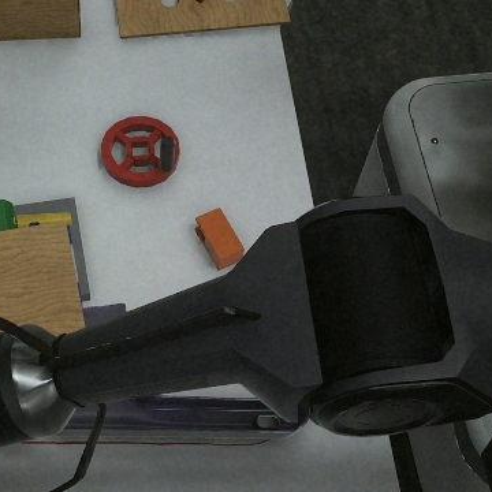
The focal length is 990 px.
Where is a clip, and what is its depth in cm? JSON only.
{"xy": [208, 233], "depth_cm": 85.9}
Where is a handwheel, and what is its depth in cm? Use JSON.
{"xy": [161, 131], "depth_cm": 92.4}
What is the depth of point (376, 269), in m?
0.428
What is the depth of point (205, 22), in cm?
99.4
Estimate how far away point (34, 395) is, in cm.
47.1
